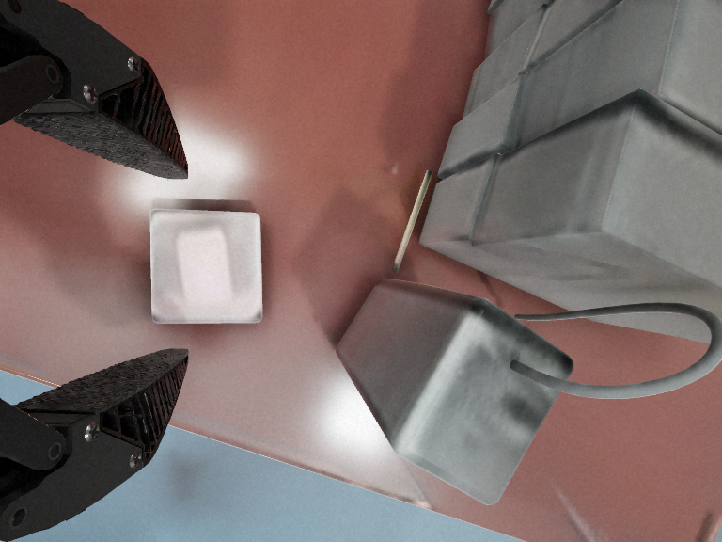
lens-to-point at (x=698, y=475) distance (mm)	292
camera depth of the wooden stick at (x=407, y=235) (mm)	245
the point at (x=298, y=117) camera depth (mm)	236
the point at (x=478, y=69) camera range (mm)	247
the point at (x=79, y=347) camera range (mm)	217
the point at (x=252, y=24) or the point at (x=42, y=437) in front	point at (x=42, y=437)
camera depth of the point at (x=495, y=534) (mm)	1101
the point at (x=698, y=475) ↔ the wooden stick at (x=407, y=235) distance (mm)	265
